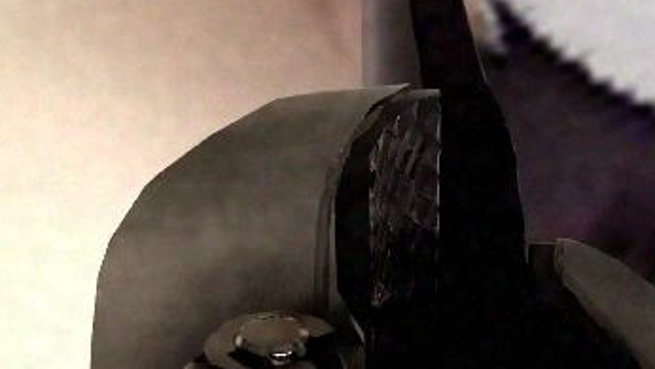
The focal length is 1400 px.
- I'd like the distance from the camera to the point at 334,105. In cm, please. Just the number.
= 11.3
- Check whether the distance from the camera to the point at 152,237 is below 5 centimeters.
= No.
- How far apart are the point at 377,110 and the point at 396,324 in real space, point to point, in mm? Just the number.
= 19
